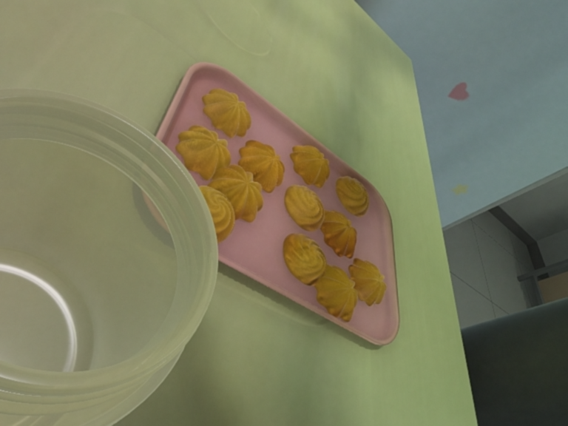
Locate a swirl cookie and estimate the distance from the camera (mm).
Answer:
(303,214), 331 mm

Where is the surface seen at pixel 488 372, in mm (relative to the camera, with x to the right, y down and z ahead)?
(212, 165, 439)

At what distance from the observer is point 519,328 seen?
0.439m

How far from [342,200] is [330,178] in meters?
0.025

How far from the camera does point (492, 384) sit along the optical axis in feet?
1.422

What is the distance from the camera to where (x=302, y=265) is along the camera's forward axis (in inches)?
11.85

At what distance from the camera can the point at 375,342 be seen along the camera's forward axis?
319 millimetres

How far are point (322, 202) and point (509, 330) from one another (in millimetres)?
254

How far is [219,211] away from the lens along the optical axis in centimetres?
26.2

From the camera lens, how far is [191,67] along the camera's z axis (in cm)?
31.9

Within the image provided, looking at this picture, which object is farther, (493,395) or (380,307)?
(493,395)

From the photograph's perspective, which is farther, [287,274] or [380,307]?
[380,307]

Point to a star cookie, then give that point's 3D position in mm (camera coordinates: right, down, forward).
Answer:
(210,150), at (-49, -42, 283)

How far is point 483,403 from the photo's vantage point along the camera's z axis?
440 millimetres

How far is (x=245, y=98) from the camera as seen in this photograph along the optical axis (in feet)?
1.187

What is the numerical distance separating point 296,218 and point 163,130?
0.393ft

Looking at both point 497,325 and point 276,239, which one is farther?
point 497,325

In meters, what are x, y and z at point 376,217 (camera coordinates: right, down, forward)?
(0.092, 0.005, 0.424)

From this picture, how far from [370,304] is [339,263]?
42 millimetres
